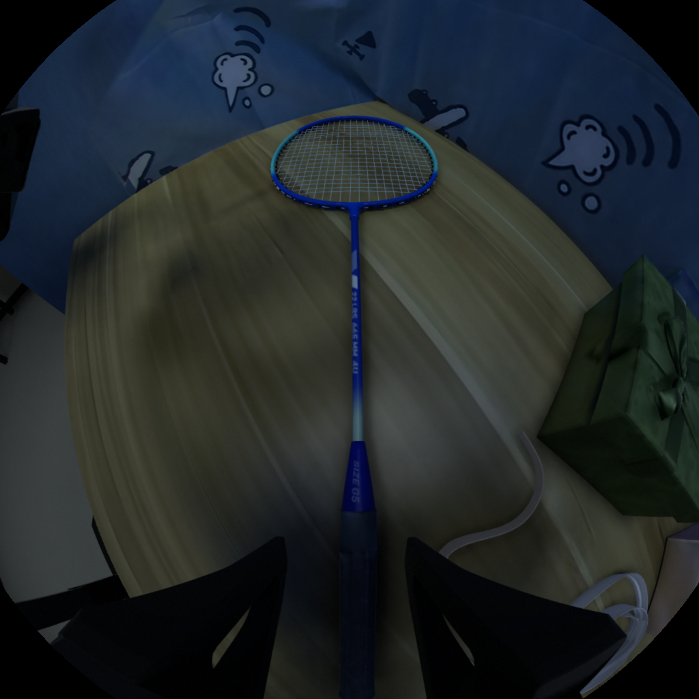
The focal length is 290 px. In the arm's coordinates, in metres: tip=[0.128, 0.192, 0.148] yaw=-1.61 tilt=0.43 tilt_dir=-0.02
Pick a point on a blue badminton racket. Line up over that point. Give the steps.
Blue badminton racket: pixel (355, 645)
Going straight down, the gripper lands at: (348, 516)
Offset right in the image ≈ 0.005 m
Offset up in the image ≈ -0.095 m
Image right, in the arm's axes = (cos(yaw), sin(yaw)) = (cos(-1.61), sin(-1.61)) = (-0.039, -0.999)
Image up, in the arm's axes = (-sin(yaw), cos(yaw)) = (0.999, -0.039)
Move = offset right * image right + offset up * image up = 0.005 * (-0.039, -0.999) + (-0.095) * (0.999, -0.039) = (-0.095, -0.001) m
New position = tip + move = (0.128, 0.192) + (-0.095, -0.001) = (0.033, 0.191) m
Distance to move = sqrt((-0.095)^2 + (-0.001)^2) = 0.095 m
Lined up before moving (within 0.02 m)? 0.095 >= 0.02, so no
